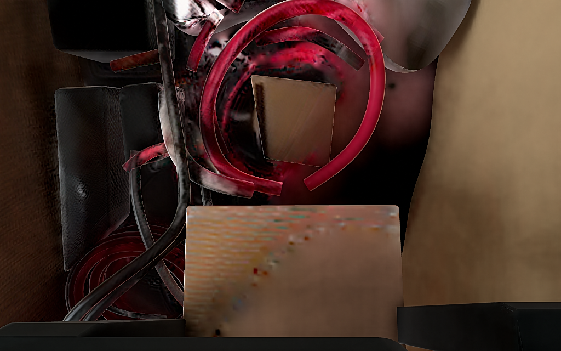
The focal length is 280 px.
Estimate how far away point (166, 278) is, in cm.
12.0
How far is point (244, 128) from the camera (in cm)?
17.0
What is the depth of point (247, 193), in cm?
11.5
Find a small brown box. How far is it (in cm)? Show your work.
Location: (299, 139)
Opposite edges: (285, 161), (294, 79)
Size in pixels = sqrt((294 - 285)^2 + (161 - 79)^2) = 82 px
Actual size: about 3.6 cm
Distance = focal length * actual size / size in pixels = 280 * 3.6 / 82 = 12.3 cm
